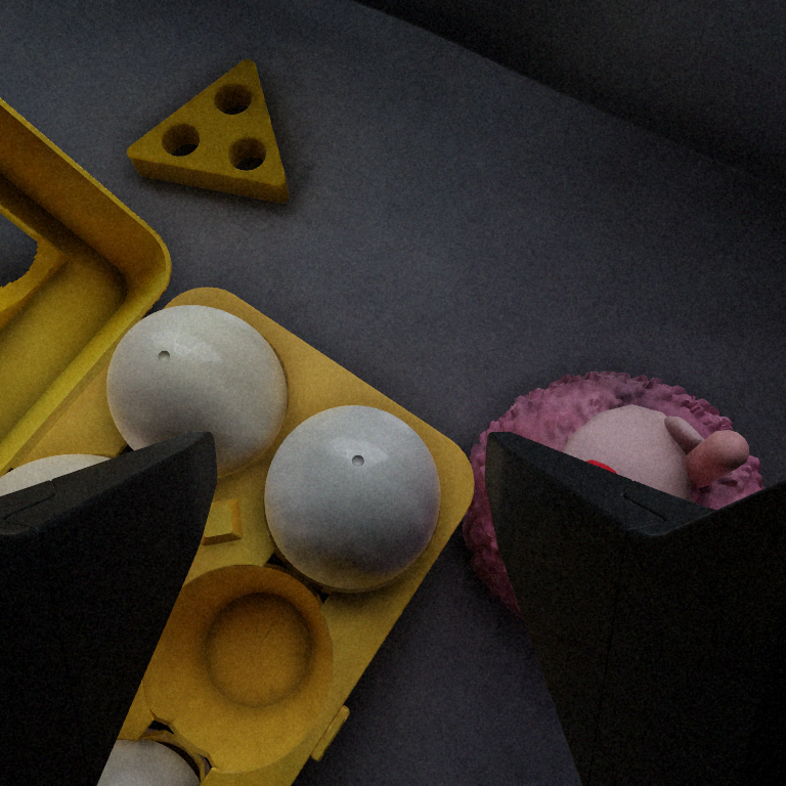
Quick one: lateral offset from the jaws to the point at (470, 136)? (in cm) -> About 3.7 centimetres to the right.
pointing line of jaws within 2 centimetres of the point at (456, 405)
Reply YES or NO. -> NO
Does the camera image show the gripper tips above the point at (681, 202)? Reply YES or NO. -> NO.
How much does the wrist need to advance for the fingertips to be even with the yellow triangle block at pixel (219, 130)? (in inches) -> About 4.1 inches, forward only.
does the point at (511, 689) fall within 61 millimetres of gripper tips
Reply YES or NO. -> NO
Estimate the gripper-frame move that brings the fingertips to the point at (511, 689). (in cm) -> In the gripper's frame, the offset from the fingertips to the point at (511, 689) is 4.0 centimetres to the right, 7.5 centimetres down and 2.0 centimetres forward.
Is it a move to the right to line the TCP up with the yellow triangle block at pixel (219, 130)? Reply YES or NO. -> NO
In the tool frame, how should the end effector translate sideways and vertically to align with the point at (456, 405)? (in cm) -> It's 2.9 centimetres to the right and 1.2 centimetres down.
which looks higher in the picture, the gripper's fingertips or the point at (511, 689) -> In the picture, the gripper's fingertips appear higher than the point at (511, 689).
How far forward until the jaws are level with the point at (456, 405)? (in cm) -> Still 6.4 centimetres.
